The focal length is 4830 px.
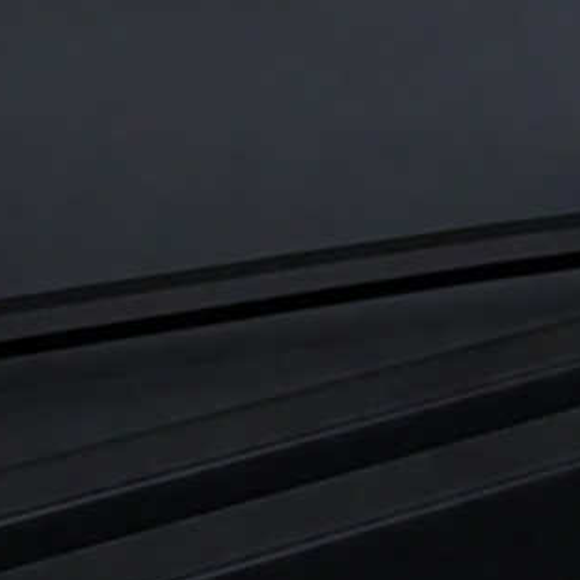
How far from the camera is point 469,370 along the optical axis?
0.401 m

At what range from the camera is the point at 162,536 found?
1.149 ft

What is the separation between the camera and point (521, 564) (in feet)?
1.216

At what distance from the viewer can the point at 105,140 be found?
0.611 m

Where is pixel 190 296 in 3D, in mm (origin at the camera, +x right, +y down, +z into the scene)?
(-10, 1, 489)

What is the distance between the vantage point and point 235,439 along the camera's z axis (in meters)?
0.377

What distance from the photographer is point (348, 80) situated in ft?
2.153

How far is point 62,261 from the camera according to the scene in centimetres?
54.4

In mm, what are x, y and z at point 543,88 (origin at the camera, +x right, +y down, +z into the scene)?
(34, -27, 655)

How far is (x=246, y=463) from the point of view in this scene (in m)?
0.374

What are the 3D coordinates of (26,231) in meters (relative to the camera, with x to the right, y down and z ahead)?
(-0.030, -0.007, 0.558)

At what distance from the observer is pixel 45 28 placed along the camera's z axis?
0.688 m
